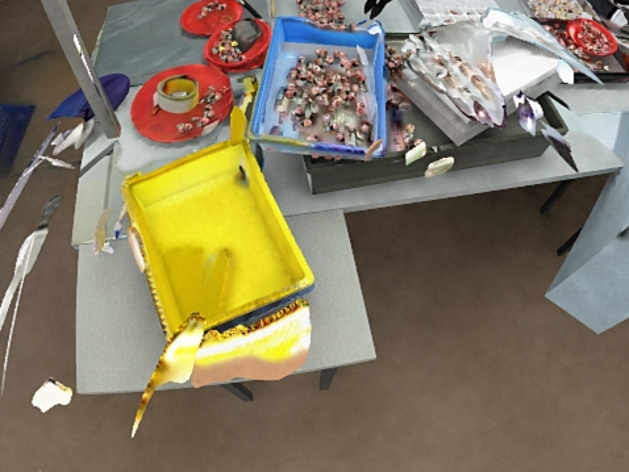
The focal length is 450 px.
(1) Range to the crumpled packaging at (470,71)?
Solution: 0.840 meters, roughly.
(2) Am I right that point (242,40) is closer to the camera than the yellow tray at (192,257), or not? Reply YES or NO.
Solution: NO.
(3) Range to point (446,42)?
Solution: It's roughly 0.873 meters from the lens.
